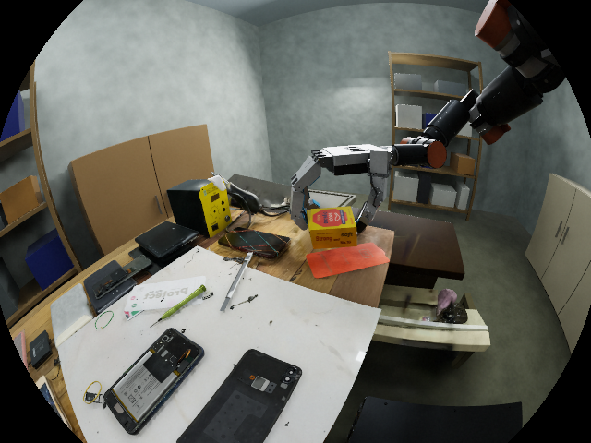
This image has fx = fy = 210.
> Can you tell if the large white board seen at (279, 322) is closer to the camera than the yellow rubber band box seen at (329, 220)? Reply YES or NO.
YES.
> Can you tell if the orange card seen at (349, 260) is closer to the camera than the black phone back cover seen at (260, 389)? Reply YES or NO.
NO.
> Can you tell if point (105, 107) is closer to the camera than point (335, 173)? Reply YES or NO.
NO.
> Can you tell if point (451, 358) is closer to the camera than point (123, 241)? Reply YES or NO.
YES.
